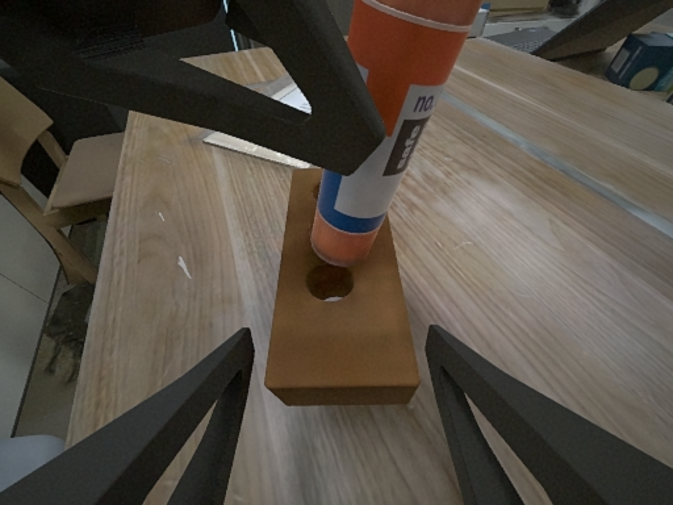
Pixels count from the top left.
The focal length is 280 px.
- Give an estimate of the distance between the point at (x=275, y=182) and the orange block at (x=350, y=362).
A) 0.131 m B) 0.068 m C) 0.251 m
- C)
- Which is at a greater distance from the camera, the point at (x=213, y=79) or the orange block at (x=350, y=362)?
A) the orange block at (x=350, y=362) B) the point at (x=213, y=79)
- A)
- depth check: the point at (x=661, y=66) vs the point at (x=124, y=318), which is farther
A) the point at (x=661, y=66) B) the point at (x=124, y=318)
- A)
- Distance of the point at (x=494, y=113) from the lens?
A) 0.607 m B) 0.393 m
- B)
